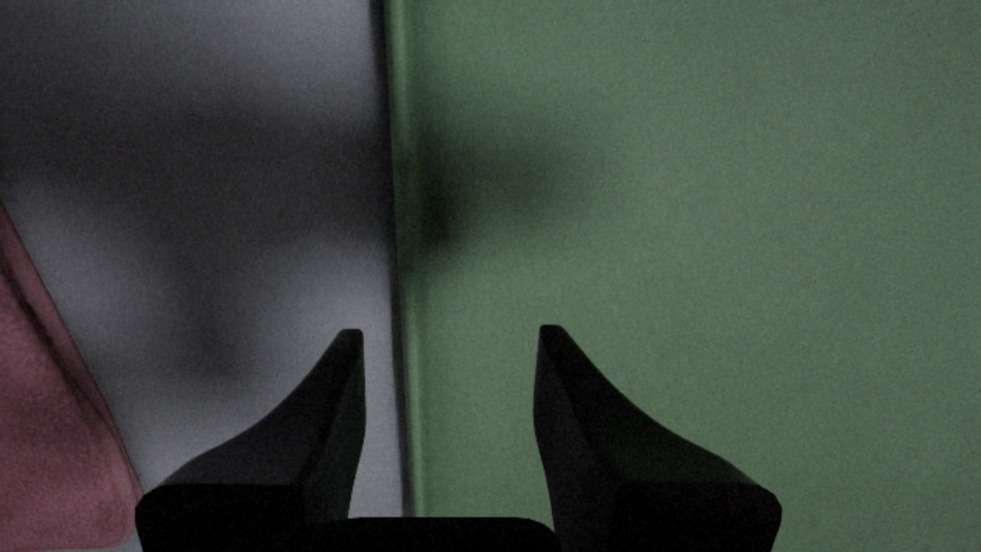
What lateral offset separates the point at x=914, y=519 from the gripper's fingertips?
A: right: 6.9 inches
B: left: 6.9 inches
A
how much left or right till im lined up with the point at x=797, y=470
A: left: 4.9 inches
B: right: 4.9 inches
B
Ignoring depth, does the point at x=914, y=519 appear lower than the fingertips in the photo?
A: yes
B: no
A
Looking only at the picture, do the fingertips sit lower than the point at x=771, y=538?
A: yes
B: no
B
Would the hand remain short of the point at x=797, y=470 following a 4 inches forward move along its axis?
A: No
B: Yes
A
